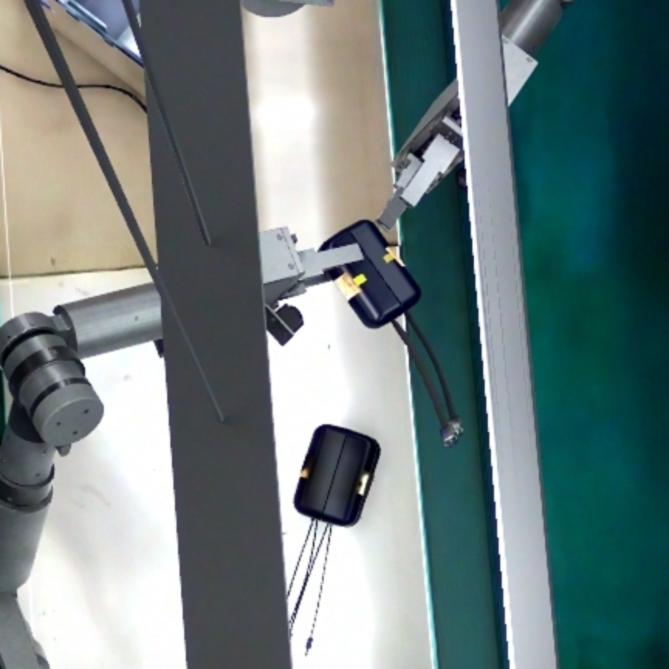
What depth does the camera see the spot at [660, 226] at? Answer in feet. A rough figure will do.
10
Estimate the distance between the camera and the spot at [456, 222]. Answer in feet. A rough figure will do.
9
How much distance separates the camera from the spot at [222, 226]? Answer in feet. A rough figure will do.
5
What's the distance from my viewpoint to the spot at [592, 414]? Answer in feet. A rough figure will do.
9
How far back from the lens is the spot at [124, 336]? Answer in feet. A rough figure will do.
8
